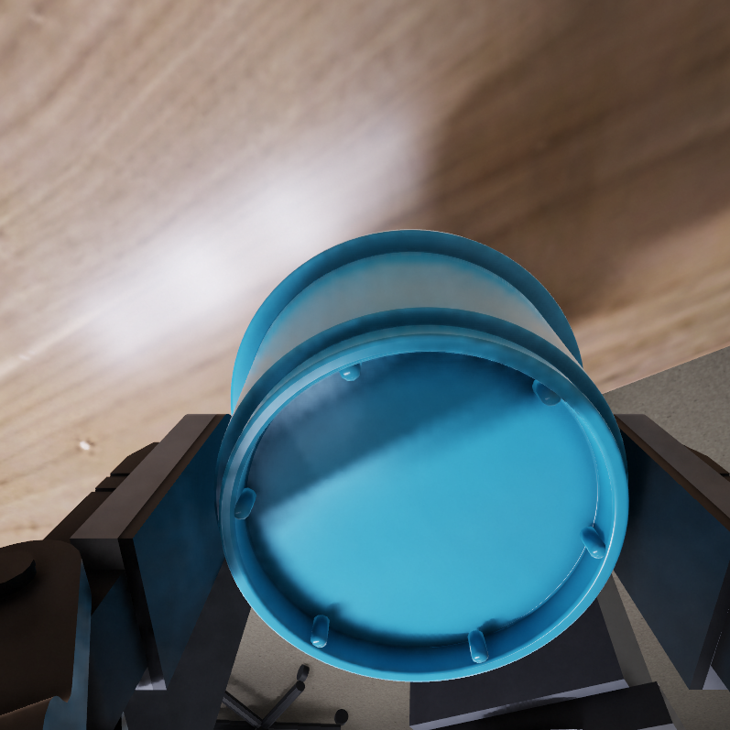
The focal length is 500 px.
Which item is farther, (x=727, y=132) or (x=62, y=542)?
(x=727, y=132)

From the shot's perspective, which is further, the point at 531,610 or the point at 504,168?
the point at 504,168

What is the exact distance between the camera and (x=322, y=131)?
0.460 ft

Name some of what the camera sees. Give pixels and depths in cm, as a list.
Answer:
- blue cup (386, 436): 6.7 cm

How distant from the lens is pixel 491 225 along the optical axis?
0.485ft

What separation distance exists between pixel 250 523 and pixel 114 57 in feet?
0.42

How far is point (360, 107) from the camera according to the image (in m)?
0.14

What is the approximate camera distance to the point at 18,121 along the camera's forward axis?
0.482 ft

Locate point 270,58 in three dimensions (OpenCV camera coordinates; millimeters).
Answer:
(-23, -77, 133)

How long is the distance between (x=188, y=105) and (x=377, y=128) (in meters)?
0.05

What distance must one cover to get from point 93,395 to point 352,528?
0.16 meters

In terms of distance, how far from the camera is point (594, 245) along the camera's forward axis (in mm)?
148

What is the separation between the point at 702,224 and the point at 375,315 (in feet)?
0.42

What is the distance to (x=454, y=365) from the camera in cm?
6.4

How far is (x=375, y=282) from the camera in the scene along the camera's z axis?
0.08 meters

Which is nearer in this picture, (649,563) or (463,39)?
(649,563)

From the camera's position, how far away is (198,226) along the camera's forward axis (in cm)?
15.7

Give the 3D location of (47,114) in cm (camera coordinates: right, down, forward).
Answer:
(-8.6, -6.8, 14.5)
